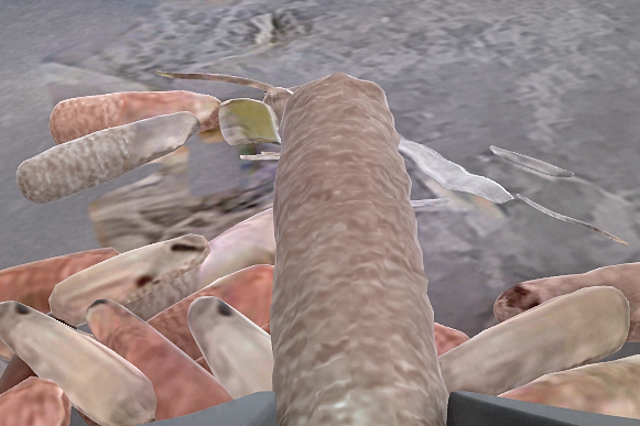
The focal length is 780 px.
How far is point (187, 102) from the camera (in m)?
0.37
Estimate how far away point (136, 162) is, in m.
0.35
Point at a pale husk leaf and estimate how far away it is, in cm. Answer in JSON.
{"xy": [470, 184], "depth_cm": 33.7}
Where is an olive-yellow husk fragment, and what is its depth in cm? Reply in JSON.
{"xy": [248, 120], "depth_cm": 35.6}
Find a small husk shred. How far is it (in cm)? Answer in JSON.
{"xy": [523, 159], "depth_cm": 35.5}
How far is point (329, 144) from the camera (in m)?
0.14
